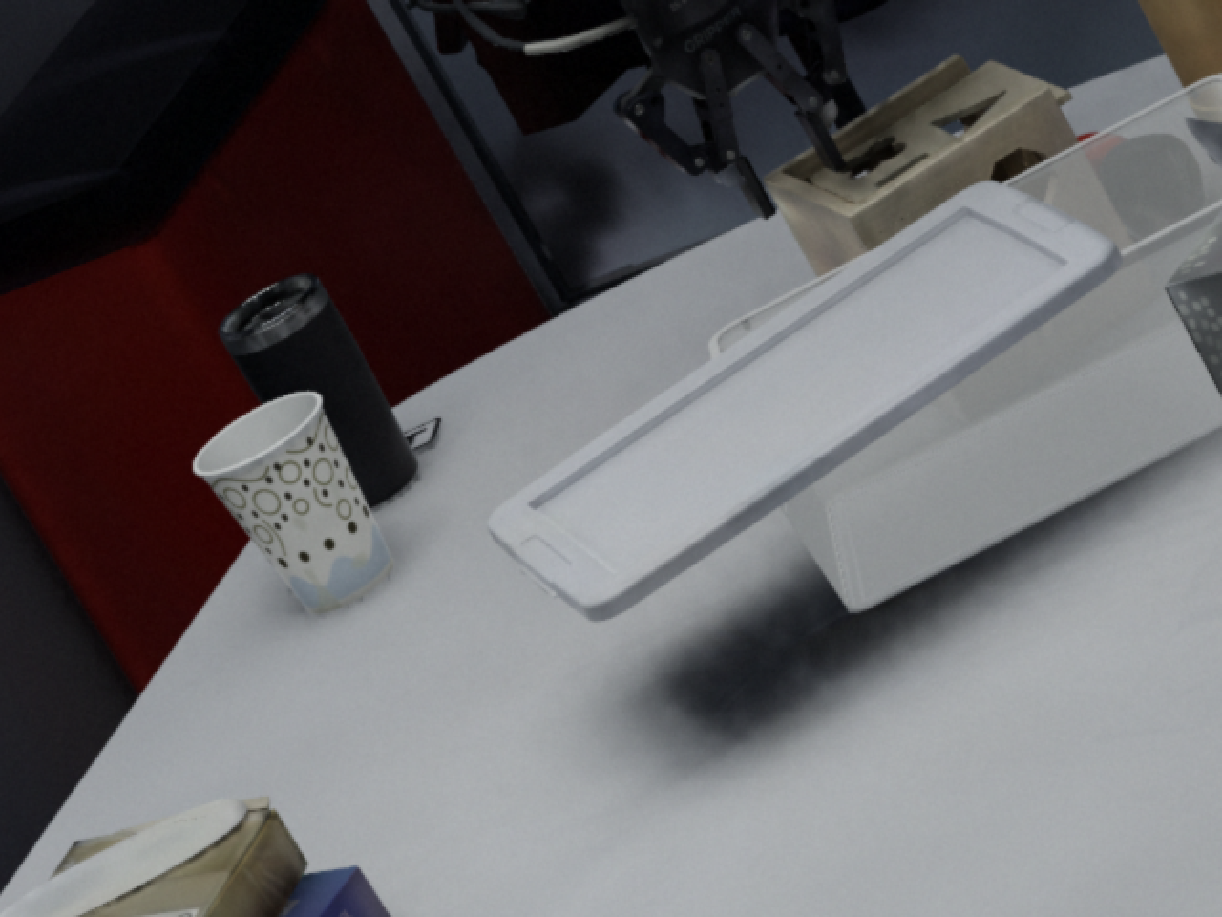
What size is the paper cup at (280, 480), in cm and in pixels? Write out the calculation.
Physical size ≈ 13.5 cm
Edge pixels: (246, 412), (343, 606)
Apparent size = √((343 − 246)² + (606 − 412)²) = 217 px
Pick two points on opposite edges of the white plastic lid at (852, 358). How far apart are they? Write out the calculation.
Physical size ≈ 34.6 cm
Edge pixels: (530, 579), (1065, 213)
Apparent size = √((1065 − 530)² + (579 − 213)²) = 648 px
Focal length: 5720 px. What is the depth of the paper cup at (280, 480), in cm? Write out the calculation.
Depth = focal length × physical size ÷ apparent size = 5720 × 13.5 ÷ 217 = 355.9 cm
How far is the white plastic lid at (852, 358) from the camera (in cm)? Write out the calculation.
Depth = focal length × physical size ÷ apparent size = 5720 × 34.6 ÷ 648 = 305.4 cm
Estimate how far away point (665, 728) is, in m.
3.059
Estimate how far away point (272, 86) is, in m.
5.097
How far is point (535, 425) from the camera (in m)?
3.569
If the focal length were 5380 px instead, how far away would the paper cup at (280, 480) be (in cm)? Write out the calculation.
Depth = focal length × physical size ÷ apparent size = 5380 × 13.5 ÷ 217 = 334.7 cm
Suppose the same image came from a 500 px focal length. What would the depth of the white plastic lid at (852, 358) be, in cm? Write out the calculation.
Depth = focal length × physical size ÷ apparent size = 500 × 34.6 ÷ 648 = 26.7 cm
